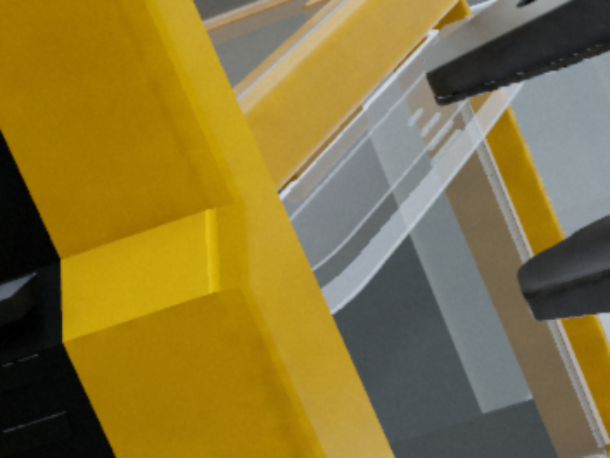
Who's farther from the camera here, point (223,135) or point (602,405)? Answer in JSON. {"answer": "point (602,405)"}
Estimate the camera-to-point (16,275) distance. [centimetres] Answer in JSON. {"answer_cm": 34.9}
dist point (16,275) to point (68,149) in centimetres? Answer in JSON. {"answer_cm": 1.9}
